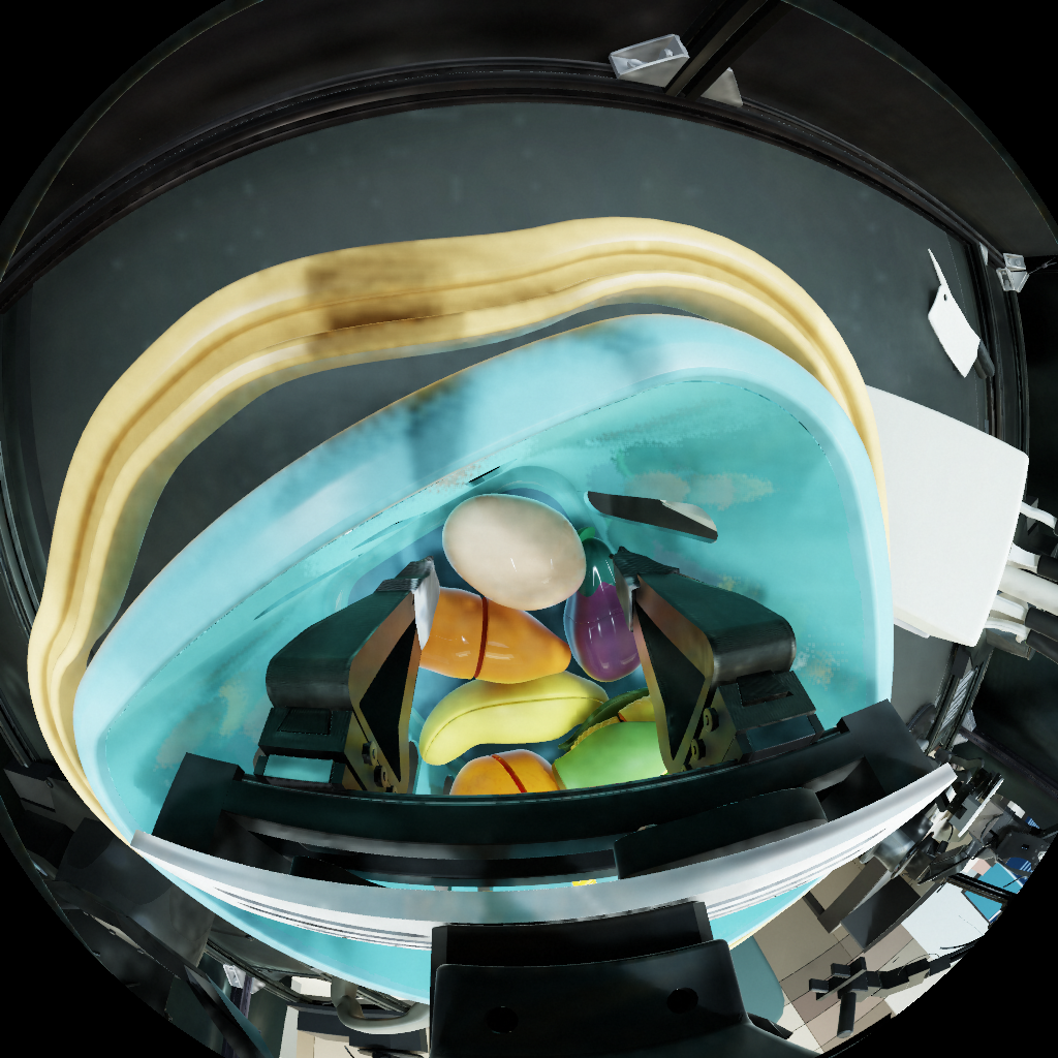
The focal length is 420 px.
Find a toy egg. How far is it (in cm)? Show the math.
Pixel: (523, 533)
Endpoints: (448, 517), (581, 583)
Span in the image = √((581 − 448)² + (583 − 517)²) = 148 px
True span ≈ 5.3 cm
Distance from the camera = focal length × true span ÷ span in the image = 420 × 5.3 ÷ 148 = 15.0 cm
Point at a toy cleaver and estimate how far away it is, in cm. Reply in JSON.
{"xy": [948, 323], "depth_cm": 20.1}
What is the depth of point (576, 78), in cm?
11.5
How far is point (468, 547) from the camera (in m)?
0.141
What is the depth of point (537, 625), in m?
0.166
